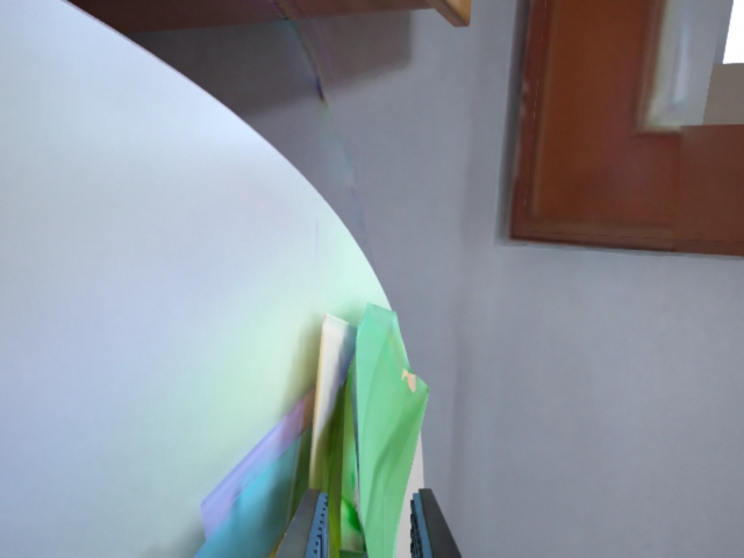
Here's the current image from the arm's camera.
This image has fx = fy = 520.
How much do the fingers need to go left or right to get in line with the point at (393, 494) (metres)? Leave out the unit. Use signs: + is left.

-0.013

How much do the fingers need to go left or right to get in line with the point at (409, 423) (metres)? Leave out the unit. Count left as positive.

-0.024

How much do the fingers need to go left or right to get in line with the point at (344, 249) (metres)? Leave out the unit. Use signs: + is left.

0.012

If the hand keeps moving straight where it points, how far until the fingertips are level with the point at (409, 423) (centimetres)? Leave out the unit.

13.7

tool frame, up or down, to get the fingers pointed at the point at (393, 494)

down

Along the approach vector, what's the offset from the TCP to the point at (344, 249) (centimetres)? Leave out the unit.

5.8

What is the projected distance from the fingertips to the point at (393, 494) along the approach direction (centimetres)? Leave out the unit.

11.2

